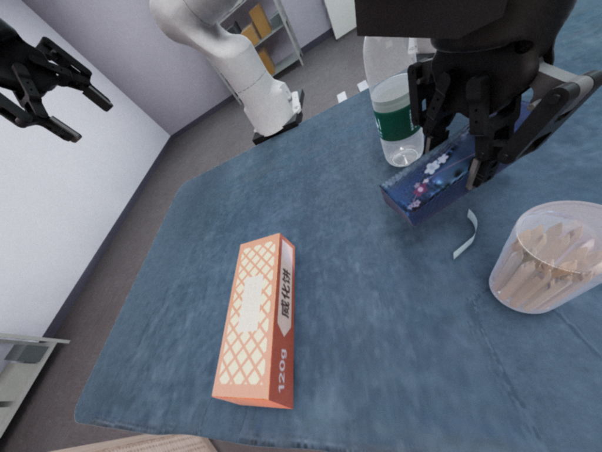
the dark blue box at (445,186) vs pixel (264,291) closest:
dark blue box at (445,186)
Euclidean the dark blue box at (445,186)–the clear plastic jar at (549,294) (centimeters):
11.4
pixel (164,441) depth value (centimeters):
87.5
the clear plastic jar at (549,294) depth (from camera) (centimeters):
16.3
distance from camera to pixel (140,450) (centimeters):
79.3
